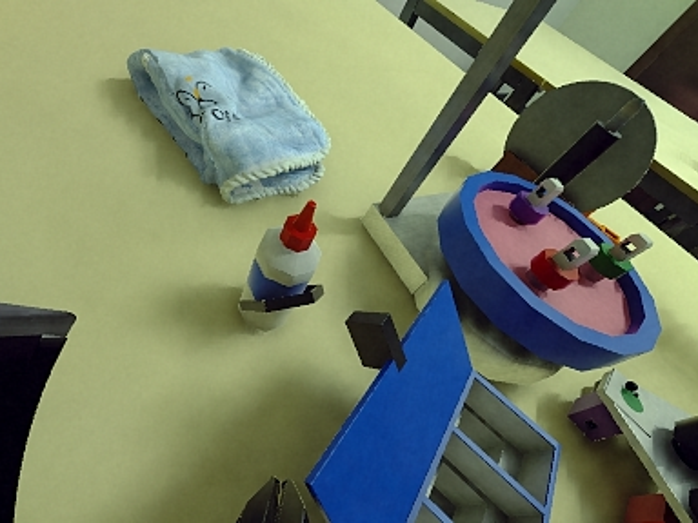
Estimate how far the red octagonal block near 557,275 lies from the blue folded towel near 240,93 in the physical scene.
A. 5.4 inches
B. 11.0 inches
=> B
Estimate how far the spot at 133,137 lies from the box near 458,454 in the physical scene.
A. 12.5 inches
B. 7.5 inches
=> A
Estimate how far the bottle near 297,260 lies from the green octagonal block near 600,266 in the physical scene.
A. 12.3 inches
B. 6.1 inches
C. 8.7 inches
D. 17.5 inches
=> C
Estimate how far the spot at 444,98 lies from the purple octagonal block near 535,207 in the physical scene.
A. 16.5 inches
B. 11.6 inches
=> A
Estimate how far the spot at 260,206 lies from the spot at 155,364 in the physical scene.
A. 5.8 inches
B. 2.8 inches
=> A
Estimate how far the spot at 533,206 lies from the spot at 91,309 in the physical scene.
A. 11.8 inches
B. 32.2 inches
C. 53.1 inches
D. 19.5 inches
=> A
